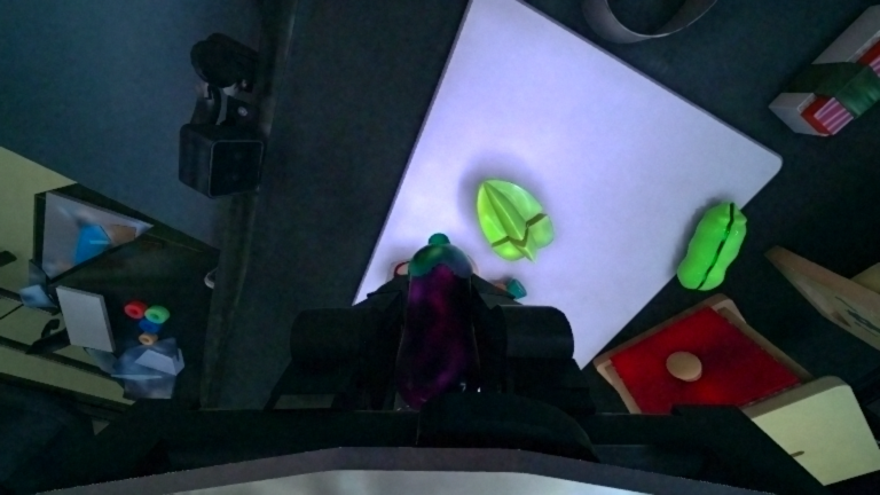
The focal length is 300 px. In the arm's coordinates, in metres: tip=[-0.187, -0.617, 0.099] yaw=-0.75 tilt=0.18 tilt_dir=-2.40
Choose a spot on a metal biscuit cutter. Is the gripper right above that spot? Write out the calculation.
Metal biscuit cutter: at (685, 16)
Going straight down, the gripper lands at: (440, 210)
Error right in the picture: about 0.154 m
Error up in the picture: about 0.135 m
Picture right, in the arm's axes = (cos(yaw), sin(yaw)) = (cos(-0.75), sin(-0.75)) = (0.732, -0.682)
Picture up, in the arm's axes = (-sin(yaw), cos(yaw)) = (0.682, 0.732)
Move = error right * picture right + error up * picture up = 0.154 * (0.732, -0.682) + 0.135 * (0.682, 0.732) = (0.205, -0.006) m
Goal = tip + move = (-0.187, -0.617) + (0.205, -0.006) = (0.018, -0.623) m
Distance to move = sqrt(0.205^2 + (-0.006)^2) = 0.205 m
Lined up (within 0.02 m)? 0.205 >= 0.02, so no
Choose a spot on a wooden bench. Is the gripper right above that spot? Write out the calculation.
Wooden bench: at (857, 314)
Going straight down, the gripper lands at: (440, 210)
Error right in the picture: about 0.333 m
Error up in the picture: about -0.063 m
Picture right, in the arm's axes = (cos(yaw), sin(yaw)) = (cos(-0.75), sin(-0.75)) = (0.732, -0.682)
Picture up, in the arm's axes = (-sin(yaw), cos(yaw)) = (0.682, 0.732)
Move = error right * picture right + error up * picture up = 0.333 * (0.732, -0.682) + (-0.063) * (0.682, 0.732) = (0.201, -0.273) m
Goal = tip + move = (-0.187, -0.617) + (0.201, -0.273) = (0.014, -0.890) m
Distance to move = sqrt(0.201^2 + (-0.273)^2) = 0.339 m
Lined up (within 0.02 m)? 0.339 >= 0.02, so no
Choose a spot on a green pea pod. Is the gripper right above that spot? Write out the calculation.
Green pea pod: at (729, 244)
Going straight down, the gripper lands at: (440, 210)
Error right in the picture: about 0.235 m
Error up in the picture: about -0.016 m
Picture right, in the arm's axes = (cos(yaw), sin(yaw)) = (cos(-0.75), sin(-0.75)) = (0.732, -0.682)
Picture up, in the arm's axes = (-sin(yaw), cos(yaw)) = (0.682, 0.732)
Move = error right * picture right + error up * picture up = 0.235 * (0.732, -0.682) + (-0.016) * (0.682, 0.732) = (0.161, -0.172) m
Goal = tip + move = (-0.187, -0.617) + (0.161, -0.172) = (-0.026, -0.789) m
Distance to move = sqrt(0.161^2 + (-0.172)^2) = 0.236 m
Lined up (within 0.02 m)? 0.236 >= 0.02, so no
